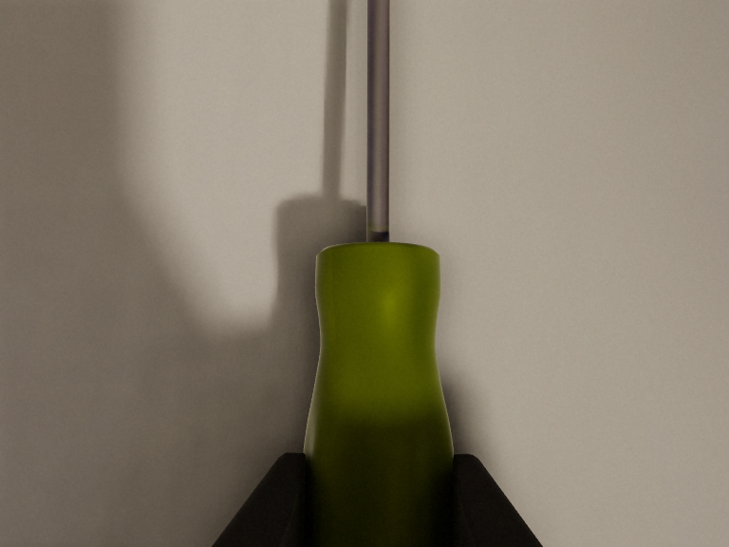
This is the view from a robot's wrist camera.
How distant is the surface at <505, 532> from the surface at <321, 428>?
27 mm.
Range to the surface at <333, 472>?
100 mm.
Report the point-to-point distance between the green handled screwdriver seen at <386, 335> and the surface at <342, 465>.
16 mm.
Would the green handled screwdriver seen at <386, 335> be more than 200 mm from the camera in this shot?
No.
